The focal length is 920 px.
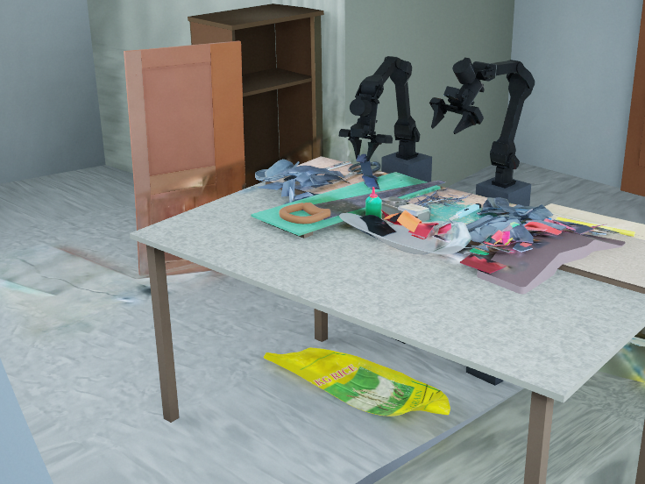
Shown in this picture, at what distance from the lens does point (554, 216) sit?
3010 mm

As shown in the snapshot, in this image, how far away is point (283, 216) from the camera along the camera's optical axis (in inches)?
117.31

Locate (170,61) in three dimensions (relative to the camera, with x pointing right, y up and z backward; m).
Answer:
(-0.667, 0.791, -4.041)

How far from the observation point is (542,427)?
7.111ft

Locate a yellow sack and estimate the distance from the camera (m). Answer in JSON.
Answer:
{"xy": [357, 377], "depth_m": 3.475}

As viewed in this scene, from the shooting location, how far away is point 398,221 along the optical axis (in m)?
2.849

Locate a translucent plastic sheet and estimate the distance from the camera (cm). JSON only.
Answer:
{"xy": [413, 242], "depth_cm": 288.0}

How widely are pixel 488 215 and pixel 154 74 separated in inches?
69.55

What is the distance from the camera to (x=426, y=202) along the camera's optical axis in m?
3.122

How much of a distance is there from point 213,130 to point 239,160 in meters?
0.207

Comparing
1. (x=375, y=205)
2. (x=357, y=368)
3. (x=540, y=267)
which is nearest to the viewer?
(x=540, y=267)

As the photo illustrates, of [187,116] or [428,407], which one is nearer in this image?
[428,407]

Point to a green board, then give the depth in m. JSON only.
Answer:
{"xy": [344, 191], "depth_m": 3.229}

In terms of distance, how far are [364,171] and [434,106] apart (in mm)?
410

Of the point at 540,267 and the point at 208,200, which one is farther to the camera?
the point at 208,200

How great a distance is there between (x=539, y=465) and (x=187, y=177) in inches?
98.64

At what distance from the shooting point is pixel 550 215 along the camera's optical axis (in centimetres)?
299.2

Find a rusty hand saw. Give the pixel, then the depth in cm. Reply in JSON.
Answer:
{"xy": [314, 210], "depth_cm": 300.9}

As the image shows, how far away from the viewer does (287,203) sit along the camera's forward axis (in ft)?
10.259

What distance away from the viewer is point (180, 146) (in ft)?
13.807

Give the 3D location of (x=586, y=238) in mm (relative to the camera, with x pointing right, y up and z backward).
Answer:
(787, 9, -2739)
